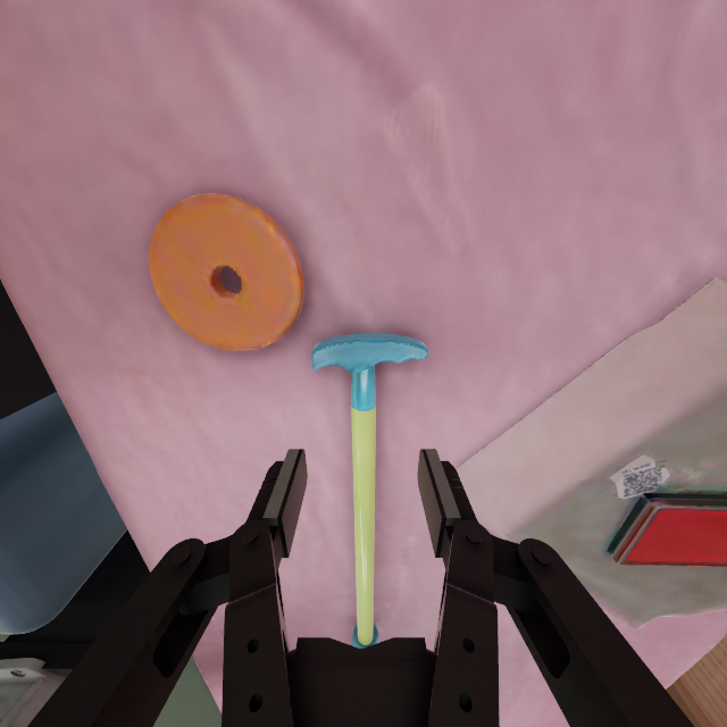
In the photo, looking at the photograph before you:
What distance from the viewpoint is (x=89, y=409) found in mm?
216

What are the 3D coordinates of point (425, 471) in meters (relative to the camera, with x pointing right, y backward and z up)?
(0.027, -0.120, -0.047)

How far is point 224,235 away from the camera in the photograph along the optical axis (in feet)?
0.501

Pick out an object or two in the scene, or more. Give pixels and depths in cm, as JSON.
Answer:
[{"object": "red ink pad box", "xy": [626, 523], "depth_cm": 24.6}, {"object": "orange disc", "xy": [277, 293], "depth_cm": 16.6}, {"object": "long toy", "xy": [361, 360], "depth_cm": 17.9}]

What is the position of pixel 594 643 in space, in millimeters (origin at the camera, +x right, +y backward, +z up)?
(54, -65, -66)

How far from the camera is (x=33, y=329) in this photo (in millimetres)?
189

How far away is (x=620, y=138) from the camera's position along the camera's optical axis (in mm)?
147

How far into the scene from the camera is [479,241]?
16.7cm

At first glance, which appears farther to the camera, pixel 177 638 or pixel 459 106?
pixel 459 106

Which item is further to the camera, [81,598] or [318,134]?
[81,598]

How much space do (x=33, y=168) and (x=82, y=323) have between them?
87 millimetres

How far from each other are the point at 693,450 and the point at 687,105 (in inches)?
9.06

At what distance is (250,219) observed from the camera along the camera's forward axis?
0.149 meters

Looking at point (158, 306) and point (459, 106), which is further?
point (158, 306)

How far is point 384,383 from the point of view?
0.677 feet

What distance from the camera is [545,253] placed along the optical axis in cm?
17.0

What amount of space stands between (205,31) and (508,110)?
0.150 m

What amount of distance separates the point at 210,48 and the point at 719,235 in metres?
0.296
